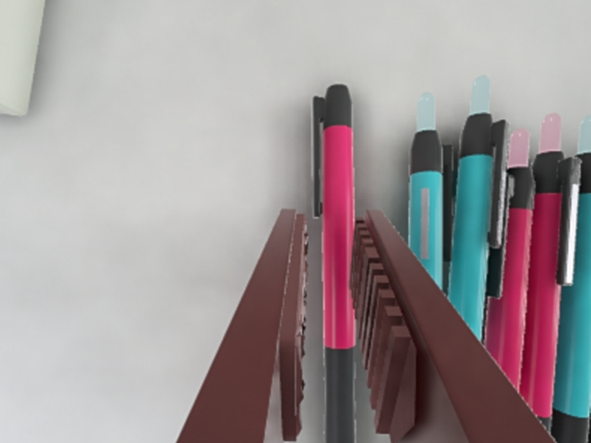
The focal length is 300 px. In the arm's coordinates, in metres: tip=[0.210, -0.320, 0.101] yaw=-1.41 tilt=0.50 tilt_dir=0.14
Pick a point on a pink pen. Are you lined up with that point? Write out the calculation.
Pink pen: pixel (555, 246)
Where the gripper would land: (326, 251)
Gap right in the picture ≈ 0.067 m
Gap up in the picture ≈ 0.003 m
Picture right, in the arm's axes = (cos(yaw), sin(yaw)) = (cos(-1.41), sin(-1.41)) = (0.160, -0.987)
Picture up, in the arm's axes = (-sin(yaw), cos(yaw)) = (0.987, 0.160)
Move = gap right × picture right + gap up × picture up = 0.067 × (0.160, -0.987) + 0.003 × (0.987, 0.160) = (0.014, -0.066) m
New position = tip + move = (0.210, -0.320) + (0.014, -0.066) = (0.224, -0.386) m
Distance to move = √(0.014² + (-0.066)²) = 0.067 m
Lined up (within 0.02 m)? 0.067 ≥ 0.02, so no
